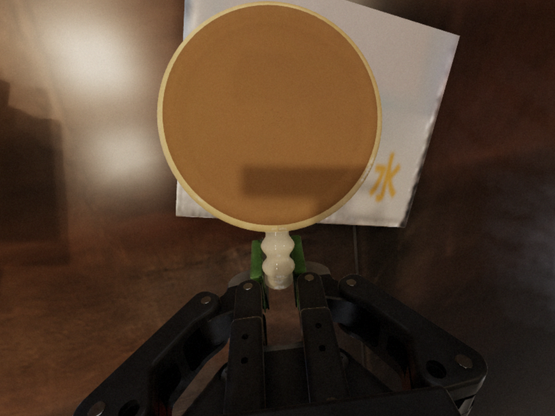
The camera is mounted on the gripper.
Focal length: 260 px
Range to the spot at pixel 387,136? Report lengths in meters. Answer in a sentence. It's roughly 0.312 metres from the lens.
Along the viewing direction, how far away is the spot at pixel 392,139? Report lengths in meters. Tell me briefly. 0.314 metres.
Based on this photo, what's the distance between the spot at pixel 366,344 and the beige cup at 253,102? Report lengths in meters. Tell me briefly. Best guess: 0.115 metres.
